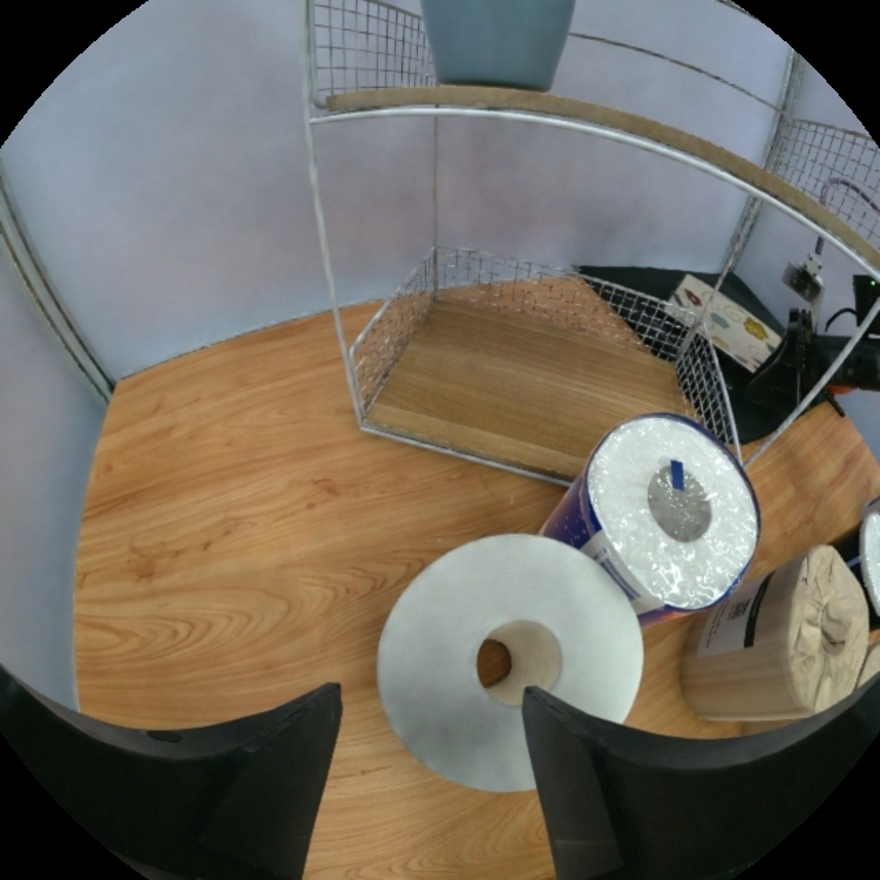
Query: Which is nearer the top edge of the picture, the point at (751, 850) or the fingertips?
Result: the fingertips
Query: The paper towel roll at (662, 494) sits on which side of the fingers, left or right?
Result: right
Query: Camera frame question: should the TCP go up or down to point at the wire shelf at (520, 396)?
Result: up
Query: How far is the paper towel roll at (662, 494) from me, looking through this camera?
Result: 15.4cm
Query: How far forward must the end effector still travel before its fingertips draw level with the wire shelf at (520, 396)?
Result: 24.2cm
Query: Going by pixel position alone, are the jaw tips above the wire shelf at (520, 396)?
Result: no
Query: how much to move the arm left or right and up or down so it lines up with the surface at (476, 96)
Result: 1.8cm right and 21.0cm up
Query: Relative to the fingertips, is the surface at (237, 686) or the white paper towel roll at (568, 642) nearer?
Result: the white paper towel roll at (568, 642)
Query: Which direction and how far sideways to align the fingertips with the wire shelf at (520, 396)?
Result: 7.5cm right
